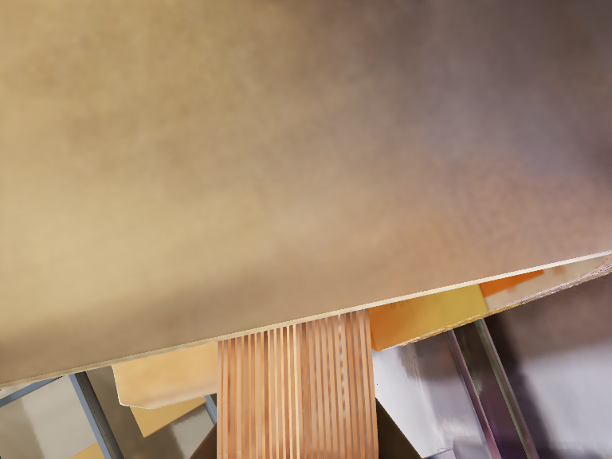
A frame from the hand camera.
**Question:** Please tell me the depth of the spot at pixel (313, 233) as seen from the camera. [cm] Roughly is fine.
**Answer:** 7

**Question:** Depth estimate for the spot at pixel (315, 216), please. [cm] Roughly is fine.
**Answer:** 7

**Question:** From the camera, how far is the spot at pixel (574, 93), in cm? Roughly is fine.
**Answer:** 10

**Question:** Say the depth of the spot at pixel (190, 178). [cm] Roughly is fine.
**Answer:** 7

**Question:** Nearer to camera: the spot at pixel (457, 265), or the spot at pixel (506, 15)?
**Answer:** spot at pixel (457, 265)

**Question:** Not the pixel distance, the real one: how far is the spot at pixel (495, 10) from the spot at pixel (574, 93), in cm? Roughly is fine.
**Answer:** 2

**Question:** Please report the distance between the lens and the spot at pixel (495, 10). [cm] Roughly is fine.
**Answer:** 10

